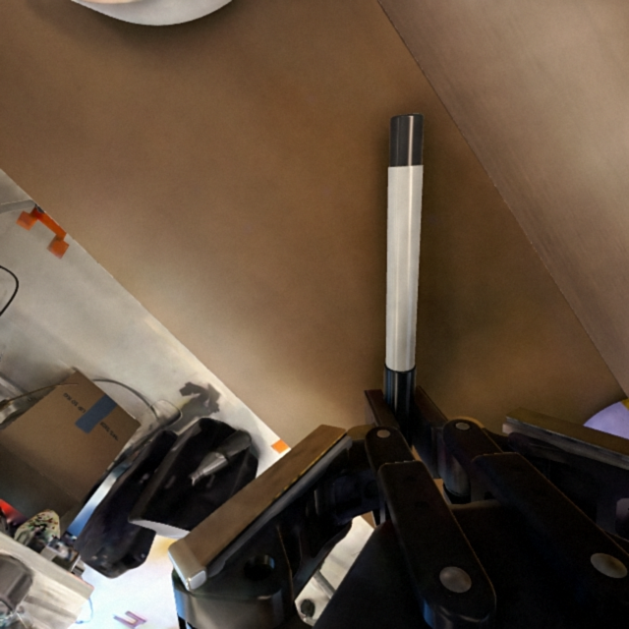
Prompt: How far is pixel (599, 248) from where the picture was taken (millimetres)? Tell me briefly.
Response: About 254 mm.

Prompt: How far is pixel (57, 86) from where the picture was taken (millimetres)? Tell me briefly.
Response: About 136 mm.

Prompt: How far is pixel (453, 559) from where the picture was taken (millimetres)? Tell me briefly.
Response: About 65 mm.

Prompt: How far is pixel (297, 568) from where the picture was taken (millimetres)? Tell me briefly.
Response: About 94 mm.

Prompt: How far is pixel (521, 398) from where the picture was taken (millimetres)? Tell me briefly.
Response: About 167 mm.

